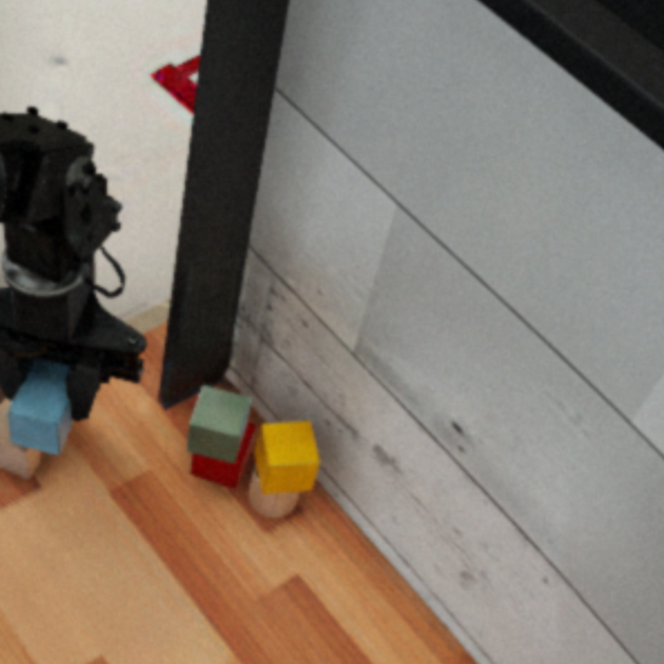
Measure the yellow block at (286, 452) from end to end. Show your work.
True size ≈ 3.9 cm
Opposite edges: (284, 423), (290, 491)
Size in the image = sqrt((290 - 284)^2 + (491 - 423)^2) = 68 px
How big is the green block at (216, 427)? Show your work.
True size ≈ 3.8 cm
Opposite edges: (209, 456), (227, 391)
Size in the image = sqrt((227 - 209)^2 + (456 - 391)^2) = 67 px
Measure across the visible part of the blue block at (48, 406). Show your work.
True size ≈ 3.1 cm
Opposite edges: (13, 398), (71, 412)
Size in the image = sqrt((71 - 13)^2 + (412 - 398)^2) = 60 px
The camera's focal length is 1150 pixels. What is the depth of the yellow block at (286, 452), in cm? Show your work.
Depth = focal length * true size / size in the image = 1150 * 3.9 / 68 = 66.0 cm
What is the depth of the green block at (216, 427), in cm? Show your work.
Depth = focal length * true size / size in the image = 1150 * 3.8 / 67 = 65.2 cm
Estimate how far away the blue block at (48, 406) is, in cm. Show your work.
Depth = focal length * true size / size in the image = 1150 * 3.1 / 60 = 59.4 cm
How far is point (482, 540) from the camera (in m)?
0.577
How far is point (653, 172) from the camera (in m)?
0.384
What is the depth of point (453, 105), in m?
0.447
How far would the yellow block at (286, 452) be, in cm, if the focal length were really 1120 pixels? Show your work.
Depth = focal length * true size / size in the image = 1120 * 3.9 / 68 = 64.2 cm
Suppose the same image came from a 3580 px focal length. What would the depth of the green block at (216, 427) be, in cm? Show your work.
Depth = focal length * true size / size in the image = 3580 * 3.8 / 67 = 203.0 cm
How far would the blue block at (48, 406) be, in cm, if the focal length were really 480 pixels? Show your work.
Depth = focal length * true size / size in the image = 480 * 3.1 / 60 = 24.8 cm
